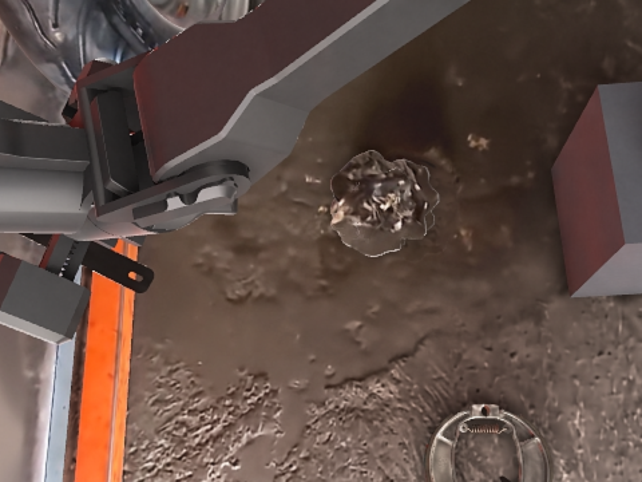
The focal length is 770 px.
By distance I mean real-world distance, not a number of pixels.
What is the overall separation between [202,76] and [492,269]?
0.522 m

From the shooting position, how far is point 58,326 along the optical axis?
47.9 centimetres

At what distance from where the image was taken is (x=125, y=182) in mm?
367

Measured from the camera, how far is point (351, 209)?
2.635ft

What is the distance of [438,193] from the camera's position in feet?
2.701

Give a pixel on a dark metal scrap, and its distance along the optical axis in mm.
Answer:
(379, 188), 798 mm

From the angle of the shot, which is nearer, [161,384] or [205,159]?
[205,159]

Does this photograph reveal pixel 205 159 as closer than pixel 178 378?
Yes

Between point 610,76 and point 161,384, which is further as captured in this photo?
point 610,76

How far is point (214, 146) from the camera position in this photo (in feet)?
1.117

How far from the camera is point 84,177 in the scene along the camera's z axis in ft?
1.233

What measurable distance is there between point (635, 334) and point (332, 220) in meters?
0.323

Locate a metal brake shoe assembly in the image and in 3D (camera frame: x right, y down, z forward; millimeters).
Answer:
(526, 439), at (194, 188, 736)

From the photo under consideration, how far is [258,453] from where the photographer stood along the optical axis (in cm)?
76.2

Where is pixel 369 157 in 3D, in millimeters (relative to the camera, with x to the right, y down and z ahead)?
(52, -89, 823)

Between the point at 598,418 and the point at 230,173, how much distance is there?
0.540 metres

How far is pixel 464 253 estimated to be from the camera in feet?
2.655

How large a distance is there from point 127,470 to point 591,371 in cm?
47.0

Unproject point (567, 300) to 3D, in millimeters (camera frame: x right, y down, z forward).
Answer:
(249, 60, 786)
